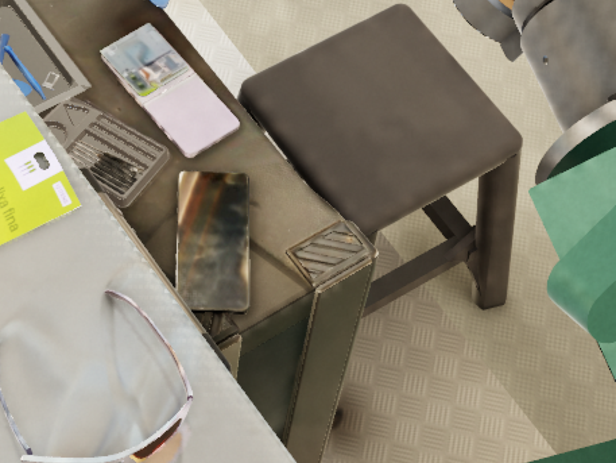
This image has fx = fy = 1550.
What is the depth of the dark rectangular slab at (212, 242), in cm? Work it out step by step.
Actual size ≈ 7.5 cm
Edges: (176, 242), (249, 242)
Apparent size = 249 − 176 = 73 px
Distance from the camera = focal length × actual size ÷ apparent size = 1550 × 7.5 ÷ 73 = 159.2 cm
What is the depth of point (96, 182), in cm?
159.5
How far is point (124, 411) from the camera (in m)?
1.254
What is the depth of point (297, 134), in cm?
202.6
